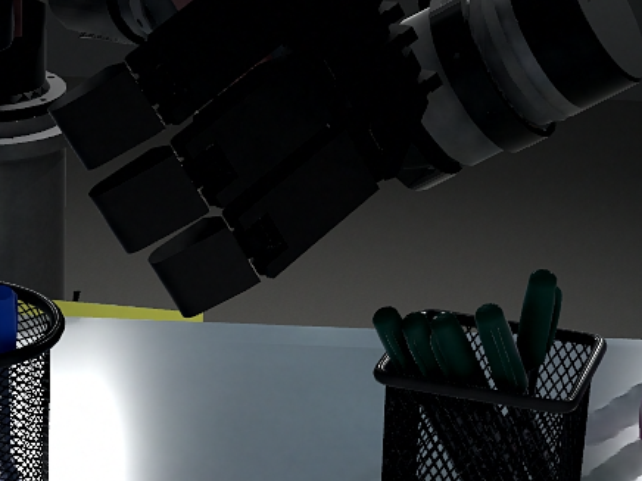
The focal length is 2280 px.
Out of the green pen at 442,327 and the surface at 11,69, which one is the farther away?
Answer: surface at 11,69
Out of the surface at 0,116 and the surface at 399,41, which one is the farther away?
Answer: surface at 0,116
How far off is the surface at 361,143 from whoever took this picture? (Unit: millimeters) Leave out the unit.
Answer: 859
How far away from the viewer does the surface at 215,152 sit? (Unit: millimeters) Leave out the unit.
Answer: 826
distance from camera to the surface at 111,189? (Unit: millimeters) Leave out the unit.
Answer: 817
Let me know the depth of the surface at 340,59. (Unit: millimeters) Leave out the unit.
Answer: 851
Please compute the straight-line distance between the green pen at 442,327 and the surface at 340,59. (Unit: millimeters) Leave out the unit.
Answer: 110
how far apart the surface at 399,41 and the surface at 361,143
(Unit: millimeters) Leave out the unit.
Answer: 64
